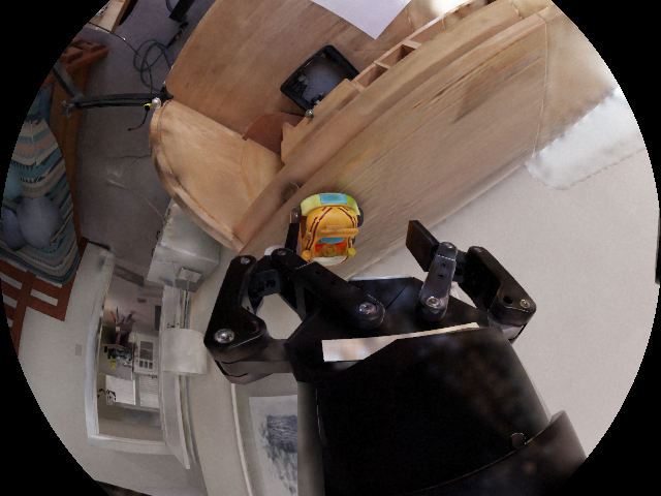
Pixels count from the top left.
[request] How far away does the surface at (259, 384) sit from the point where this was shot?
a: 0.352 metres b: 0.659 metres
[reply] b
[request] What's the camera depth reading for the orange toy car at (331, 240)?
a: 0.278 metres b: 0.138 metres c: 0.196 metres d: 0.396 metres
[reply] a
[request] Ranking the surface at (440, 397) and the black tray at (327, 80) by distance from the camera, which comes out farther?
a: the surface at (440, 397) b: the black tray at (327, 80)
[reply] b
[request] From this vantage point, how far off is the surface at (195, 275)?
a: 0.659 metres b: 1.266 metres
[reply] b
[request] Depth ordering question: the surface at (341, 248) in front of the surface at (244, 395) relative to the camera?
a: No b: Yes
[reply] b
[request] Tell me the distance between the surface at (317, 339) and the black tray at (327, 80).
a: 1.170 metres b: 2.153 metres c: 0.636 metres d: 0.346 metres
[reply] c
